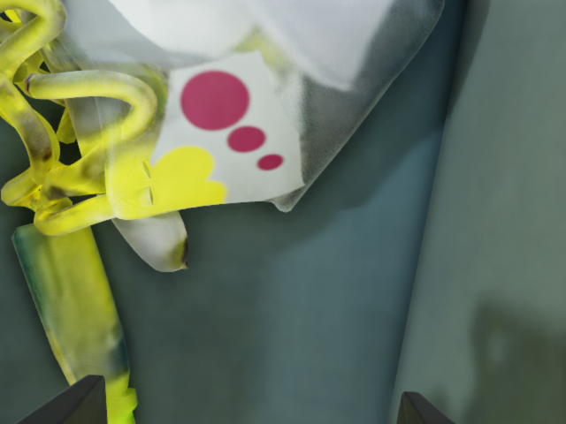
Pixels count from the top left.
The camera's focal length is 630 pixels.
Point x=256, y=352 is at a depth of 253 mm.
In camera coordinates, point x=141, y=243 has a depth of 206 mm.
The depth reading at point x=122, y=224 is 201 mm.
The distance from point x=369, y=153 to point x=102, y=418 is 160 mm.
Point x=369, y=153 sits 243 mm from the camera.
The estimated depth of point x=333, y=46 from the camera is 188 mm.
